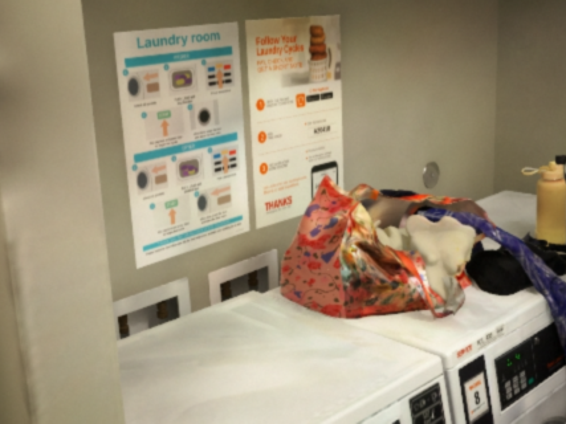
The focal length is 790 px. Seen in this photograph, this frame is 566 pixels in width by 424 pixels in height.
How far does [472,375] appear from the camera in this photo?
181.7cm

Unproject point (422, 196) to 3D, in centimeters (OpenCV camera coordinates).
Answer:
(39.7, -4.3, 225.0)

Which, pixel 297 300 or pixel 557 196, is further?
pixel 557 196

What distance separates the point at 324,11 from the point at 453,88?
0.791m

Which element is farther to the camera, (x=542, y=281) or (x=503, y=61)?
(x=503, y=61)

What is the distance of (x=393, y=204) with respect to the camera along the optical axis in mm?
2295

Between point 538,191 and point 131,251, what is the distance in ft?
4.083

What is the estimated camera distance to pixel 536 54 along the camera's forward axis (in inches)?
120.47

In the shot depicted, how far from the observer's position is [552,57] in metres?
3.014

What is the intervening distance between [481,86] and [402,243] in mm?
1253

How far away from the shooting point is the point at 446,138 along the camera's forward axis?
3.015 metres

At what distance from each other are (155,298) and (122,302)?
0.105m

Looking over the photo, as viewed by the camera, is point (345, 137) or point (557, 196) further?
point (345, 137)

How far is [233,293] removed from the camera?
2.450 m

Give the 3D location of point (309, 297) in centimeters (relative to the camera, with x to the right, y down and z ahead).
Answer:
(6.8, 22.0, 203.9)

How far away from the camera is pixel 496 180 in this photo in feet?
10.867

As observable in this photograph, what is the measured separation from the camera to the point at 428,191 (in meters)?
2.986
